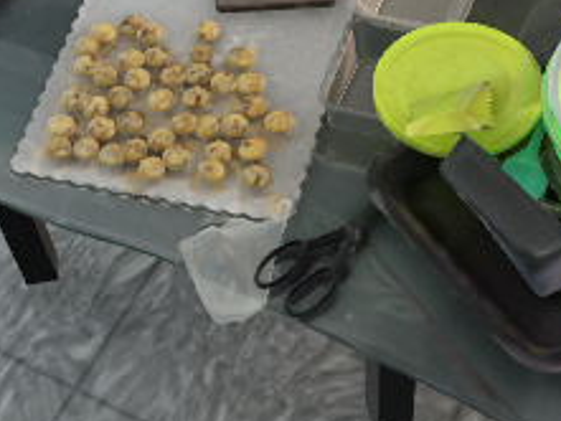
Q1. camera to the light grey scalloped sheet at x=283, y=54 distance pls
[metres]
A1. 1.50 m

Q2. camera to pixel x=178, y=16 distance pls
[metres]
A2. 1.54 m

Q3. camera to pixel x=468, y=39 distance pls
[metres]
A3. 1.44 m

Q4. camera to pixel x=437, y=239 distance pls
[metres]
A4. 1.34 m

